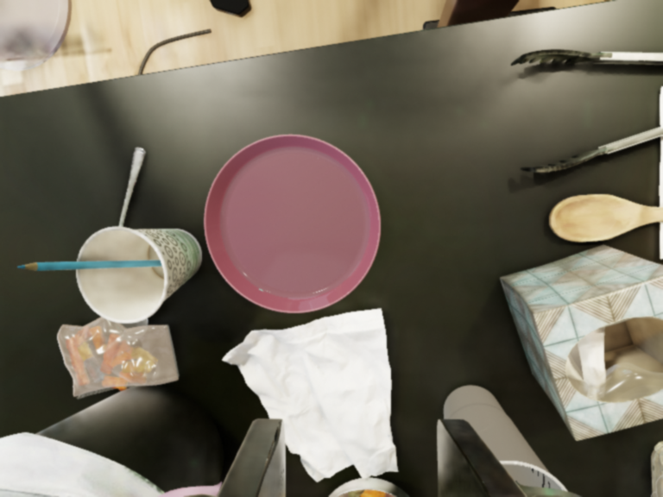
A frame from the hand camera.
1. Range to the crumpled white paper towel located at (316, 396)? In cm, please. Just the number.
54.5
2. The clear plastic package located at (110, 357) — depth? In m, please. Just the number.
0.549
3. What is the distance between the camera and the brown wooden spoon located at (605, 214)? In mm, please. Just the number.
476
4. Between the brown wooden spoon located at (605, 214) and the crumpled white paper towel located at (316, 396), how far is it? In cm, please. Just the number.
35.8
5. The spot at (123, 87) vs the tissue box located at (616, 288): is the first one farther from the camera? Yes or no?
Yes.
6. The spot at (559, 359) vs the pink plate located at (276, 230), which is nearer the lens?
spot at (559, 359)
